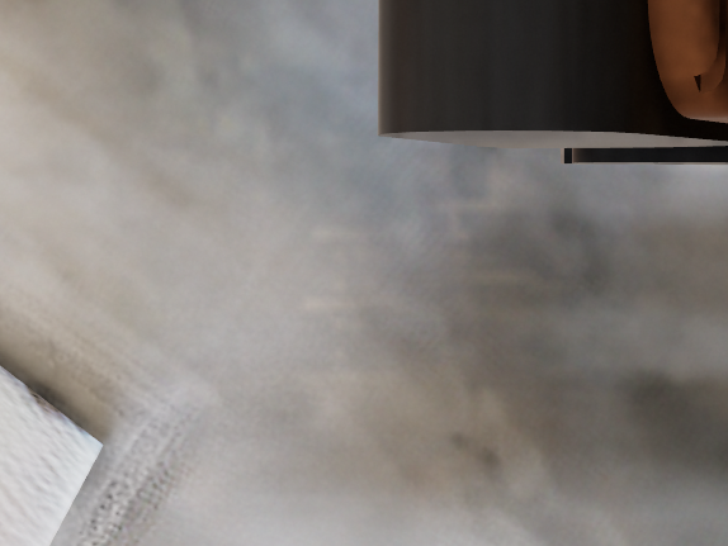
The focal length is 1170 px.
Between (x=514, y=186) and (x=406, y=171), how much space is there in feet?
0.063

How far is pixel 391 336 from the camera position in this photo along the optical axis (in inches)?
8.39

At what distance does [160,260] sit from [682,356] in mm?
96

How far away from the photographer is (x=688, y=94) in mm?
48

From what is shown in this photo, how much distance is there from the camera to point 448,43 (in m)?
0.044

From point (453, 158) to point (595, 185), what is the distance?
2.6 cm

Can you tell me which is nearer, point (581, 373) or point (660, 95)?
point (660, 95)

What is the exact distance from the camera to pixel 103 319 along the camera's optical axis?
211mm

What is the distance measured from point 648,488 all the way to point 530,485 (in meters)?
0.022

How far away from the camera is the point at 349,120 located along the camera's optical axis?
0.205 meters

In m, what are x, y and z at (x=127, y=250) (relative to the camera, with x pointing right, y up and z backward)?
(-0.042, 0.004, -0.208)

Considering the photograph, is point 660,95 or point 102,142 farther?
point 102,142

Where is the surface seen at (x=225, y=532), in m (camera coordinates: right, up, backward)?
(-0.026, -0.048, -0.220)

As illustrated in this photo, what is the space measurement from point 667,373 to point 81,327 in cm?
10.6

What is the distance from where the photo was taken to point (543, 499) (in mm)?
220

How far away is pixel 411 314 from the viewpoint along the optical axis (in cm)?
21.2

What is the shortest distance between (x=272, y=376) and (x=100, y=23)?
0.229 feet

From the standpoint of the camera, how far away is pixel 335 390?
0.705ft

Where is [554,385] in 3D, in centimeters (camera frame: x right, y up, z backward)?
(3.5, -2.0, -21.6)

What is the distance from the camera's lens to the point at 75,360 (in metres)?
0.212
